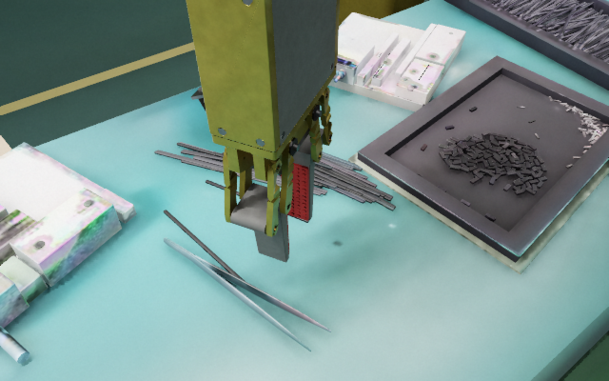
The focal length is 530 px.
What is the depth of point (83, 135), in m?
0.541
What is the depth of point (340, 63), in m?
0.579
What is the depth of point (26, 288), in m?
0.392
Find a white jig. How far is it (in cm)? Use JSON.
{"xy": [405, 57], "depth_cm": 60.5}
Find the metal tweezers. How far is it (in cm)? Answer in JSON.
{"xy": [221, 273], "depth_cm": 41.4}
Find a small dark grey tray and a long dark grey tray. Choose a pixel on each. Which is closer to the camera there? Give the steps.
Small dark grey tray: pixel (494, 96), depth: about 59.0 cm
Long dark grey tray: pixel (530, 38), depth: about 66.7 cm
Compare the depths: 59.0 < 66.7
Closer: small dark grey tray
